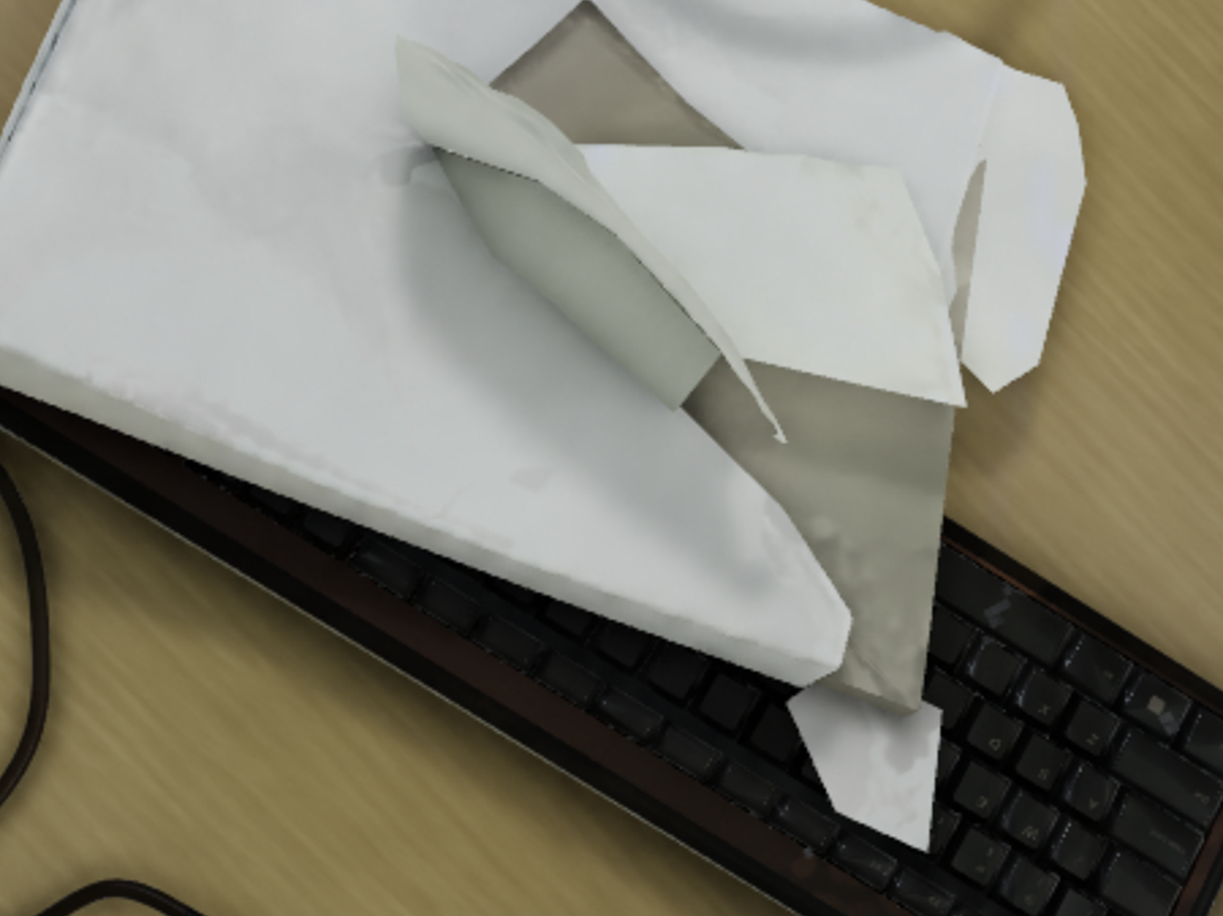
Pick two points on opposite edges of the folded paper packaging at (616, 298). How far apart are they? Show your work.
Real size ≈ 30.6 cm
Edges: (43, 41), (951, 449)
Size in pixels = √((951 - 43)² + (449 - 41)²) = 995 px
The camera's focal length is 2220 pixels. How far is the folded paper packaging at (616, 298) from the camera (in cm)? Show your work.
Distance from the camera = focal length × real size / size in pixels = 2220 × 30.6 / 995 = 68.3 cm
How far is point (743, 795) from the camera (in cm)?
69.3
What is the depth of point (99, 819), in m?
0.685
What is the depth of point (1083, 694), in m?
0.735
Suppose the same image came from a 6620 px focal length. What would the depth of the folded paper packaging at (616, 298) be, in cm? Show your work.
Distance from the camera = focal length × real size / size in pixels = 6620 × 30.6 / 995 = 203.6 cm
